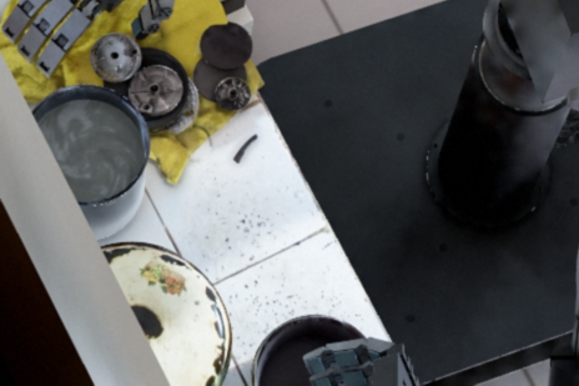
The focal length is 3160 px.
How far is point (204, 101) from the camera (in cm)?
443.0
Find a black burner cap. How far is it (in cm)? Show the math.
Position in the image: (220, 43)
Edges: (201, 52), (251, 40)
Span in the image = sqrt((251 - 201)^2 + (52 - 40)^2) = 51 px
Actual span ≈ 7.4 cm
Depth = focal length * actual span / span in the image = 3160 * 7.4 / 51 = 458.5 cm
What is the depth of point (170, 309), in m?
4.165
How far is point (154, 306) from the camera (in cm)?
416.1
